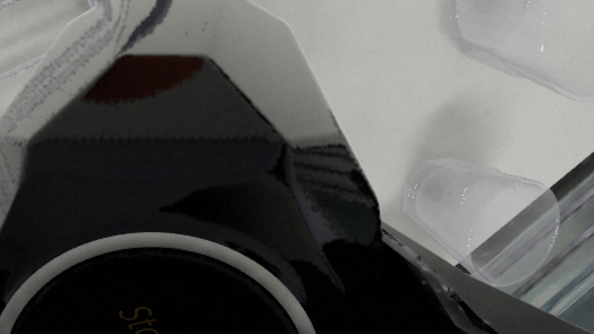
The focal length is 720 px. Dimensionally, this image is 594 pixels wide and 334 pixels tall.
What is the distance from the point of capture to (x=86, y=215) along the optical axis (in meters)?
0.091

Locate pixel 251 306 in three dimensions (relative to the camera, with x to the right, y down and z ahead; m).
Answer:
(-0.006, 0.019, 0.098)

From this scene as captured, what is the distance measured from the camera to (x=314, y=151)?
0.357 feet

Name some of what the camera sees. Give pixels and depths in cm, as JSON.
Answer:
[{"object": "black mug", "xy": [145, 152], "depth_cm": 9.6}, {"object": "small clear cup", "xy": [506, 211], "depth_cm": 46.4}]

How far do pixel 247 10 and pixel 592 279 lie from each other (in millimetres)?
487

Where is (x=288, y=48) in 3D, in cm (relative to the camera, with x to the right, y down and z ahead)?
(-0.2, -2.7, 16.1)

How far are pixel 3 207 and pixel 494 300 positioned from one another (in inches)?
2.67

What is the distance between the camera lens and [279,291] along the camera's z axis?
94 mm

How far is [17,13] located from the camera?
327 millimetres

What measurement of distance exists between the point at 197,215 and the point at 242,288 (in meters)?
0.012

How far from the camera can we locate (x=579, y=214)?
1.821 ft

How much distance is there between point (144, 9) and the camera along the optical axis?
152mm

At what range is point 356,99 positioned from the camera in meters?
0.434

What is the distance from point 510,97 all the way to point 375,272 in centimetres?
40.0

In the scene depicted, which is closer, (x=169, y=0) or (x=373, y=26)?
(x=169, y=0)

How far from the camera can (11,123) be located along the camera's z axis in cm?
11.1
